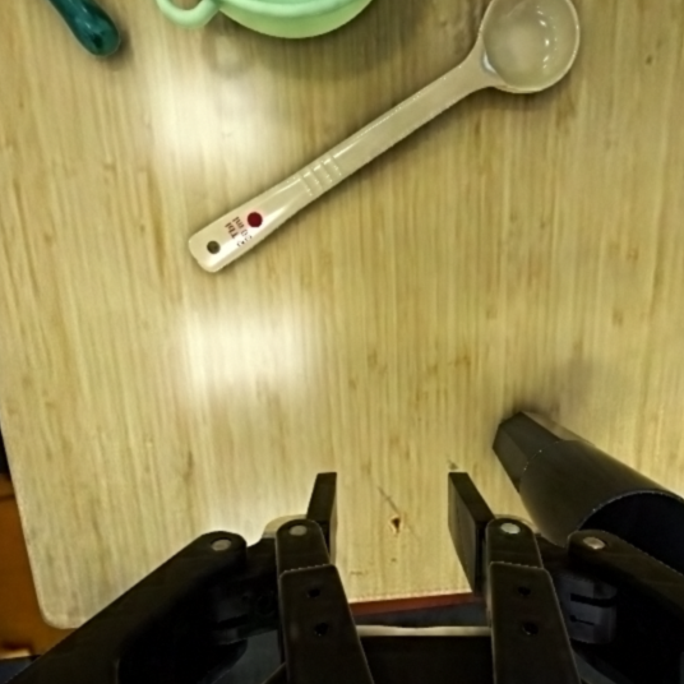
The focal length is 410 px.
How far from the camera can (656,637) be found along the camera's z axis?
88mm

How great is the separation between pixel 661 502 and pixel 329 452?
0.720 ft

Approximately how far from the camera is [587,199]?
0.291 metres

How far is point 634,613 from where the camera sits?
0.305 ft

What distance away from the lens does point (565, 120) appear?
27.8 cm

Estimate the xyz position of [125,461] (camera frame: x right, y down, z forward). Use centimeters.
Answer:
(-16.7, 9.2, 33.4)

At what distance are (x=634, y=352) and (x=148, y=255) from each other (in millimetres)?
382

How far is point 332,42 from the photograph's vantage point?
10.43 inches

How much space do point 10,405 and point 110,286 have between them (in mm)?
119

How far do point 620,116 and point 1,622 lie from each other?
1.908 meters

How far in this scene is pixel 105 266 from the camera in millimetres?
298

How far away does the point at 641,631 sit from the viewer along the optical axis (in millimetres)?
92

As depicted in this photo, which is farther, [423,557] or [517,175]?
[423,557]

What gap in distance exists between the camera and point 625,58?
0.268 m

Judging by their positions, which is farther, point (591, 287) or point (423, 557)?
point (423, 557)

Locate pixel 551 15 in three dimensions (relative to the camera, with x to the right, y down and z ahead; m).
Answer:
(0.140, -0.217, 0.254)

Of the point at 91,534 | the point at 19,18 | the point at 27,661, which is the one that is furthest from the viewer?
the point at 27,661
